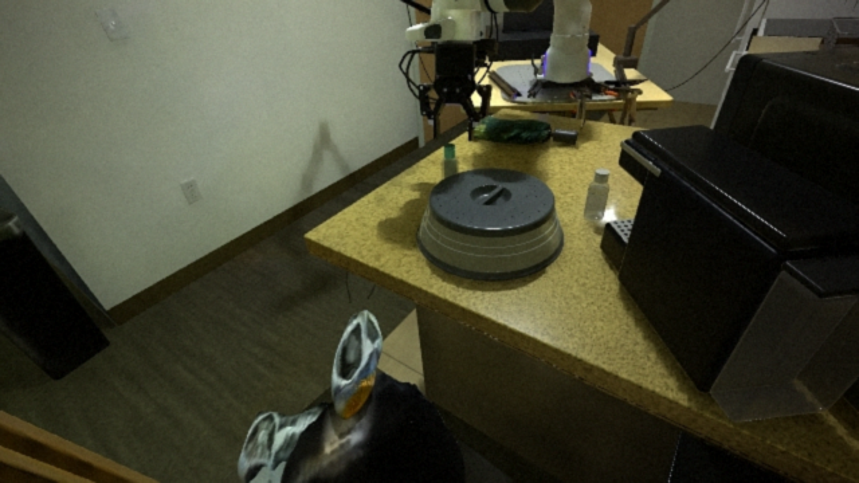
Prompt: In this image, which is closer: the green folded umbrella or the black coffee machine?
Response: The black coffee machine

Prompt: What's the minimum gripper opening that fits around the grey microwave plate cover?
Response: 23.4 cm

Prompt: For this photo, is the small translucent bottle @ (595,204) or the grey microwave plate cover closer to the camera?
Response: The grey microwave plate cover

